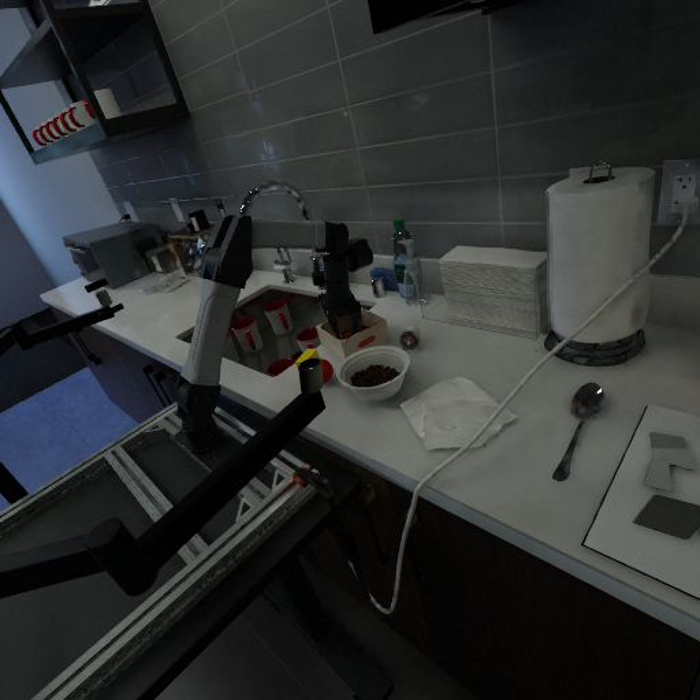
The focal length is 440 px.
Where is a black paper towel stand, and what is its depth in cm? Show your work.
Location: (600, 357)
Endpoints: (563, 360), (645, 343)
Size in pixels = sqrt((645 - 563)**2 + (360 - 343)**2) = 84 px
True size ~ 15.3 cm
Distance from the camera = focal length * true size / size in pixels = 440 * 15.3 / 84 = 80.1 cm
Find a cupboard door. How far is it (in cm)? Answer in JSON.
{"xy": [103, 345], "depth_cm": 197.4}
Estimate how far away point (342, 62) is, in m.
1.086
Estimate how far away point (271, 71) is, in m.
1.257
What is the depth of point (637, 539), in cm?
53.3
